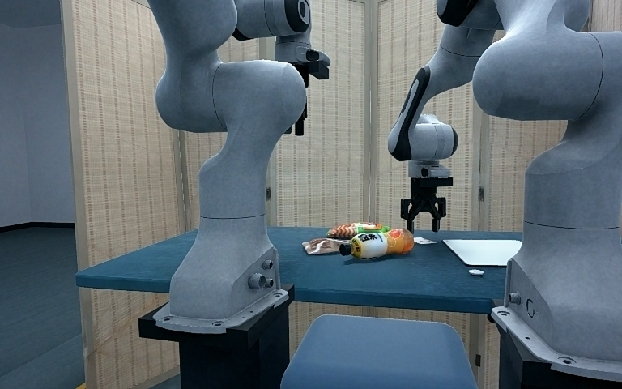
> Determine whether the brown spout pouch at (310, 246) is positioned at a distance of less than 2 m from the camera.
Yep.
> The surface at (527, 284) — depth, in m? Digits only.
0.52
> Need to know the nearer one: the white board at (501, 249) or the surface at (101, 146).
white board at (501, 249)
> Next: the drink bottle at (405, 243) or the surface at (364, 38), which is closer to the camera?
drink bottle at (405, 243)
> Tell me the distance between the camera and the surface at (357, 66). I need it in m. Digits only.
1.71
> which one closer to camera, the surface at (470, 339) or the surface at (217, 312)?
surface at (217, 312)
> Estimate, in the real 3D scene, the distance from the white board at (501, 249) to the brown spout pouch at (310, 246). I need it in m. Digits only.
0.51
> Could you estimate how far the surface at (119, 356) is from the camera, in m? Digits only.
1.59
